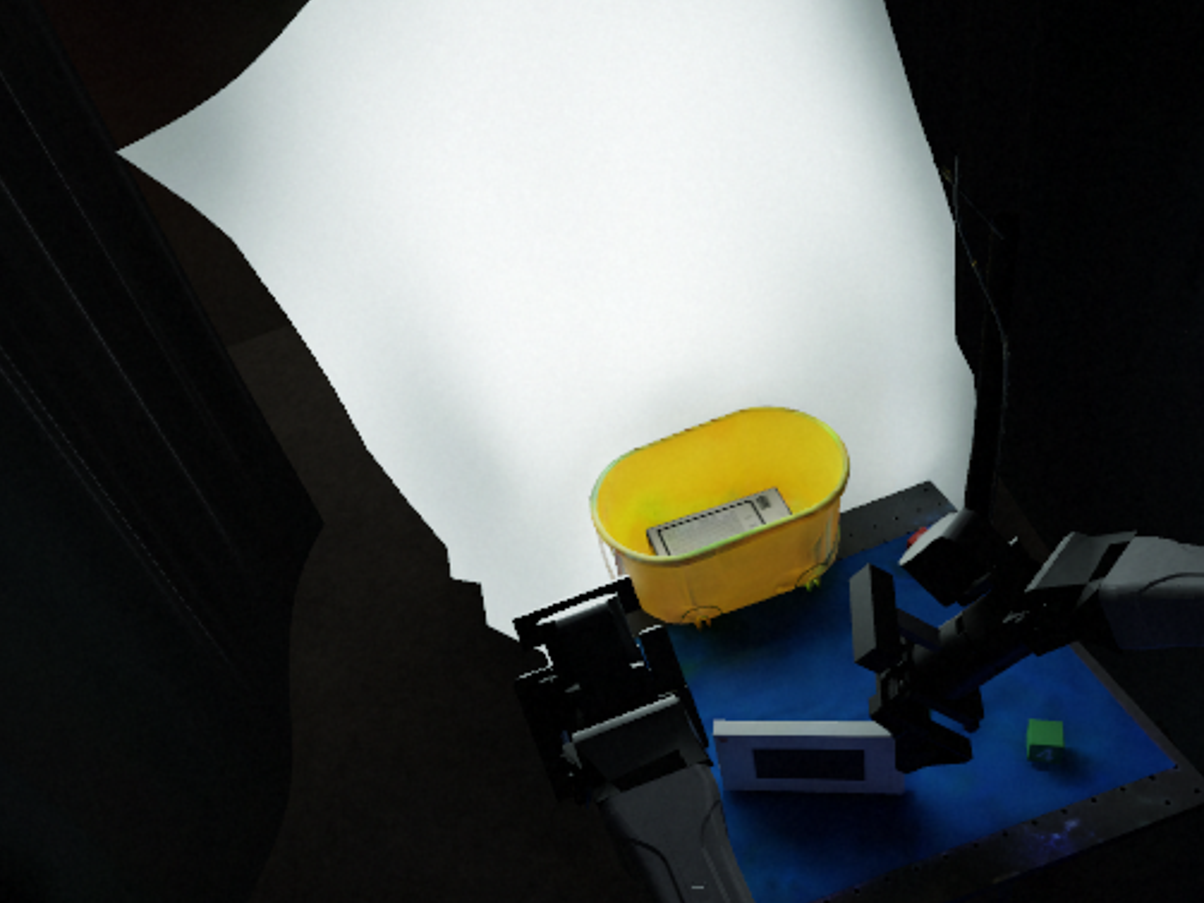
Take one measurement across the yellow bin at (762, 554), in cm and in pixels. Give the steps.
Physical size ≈ 23.3 cm
Opposite edges: (696, 426), (759, 600)
Size in pixels = √((759 − 696)² + (600 − 426)²) = 185 px
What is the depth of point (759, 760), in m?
0.994
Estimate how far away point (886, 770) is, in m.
0.970
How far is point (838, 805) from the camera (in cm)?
100.5
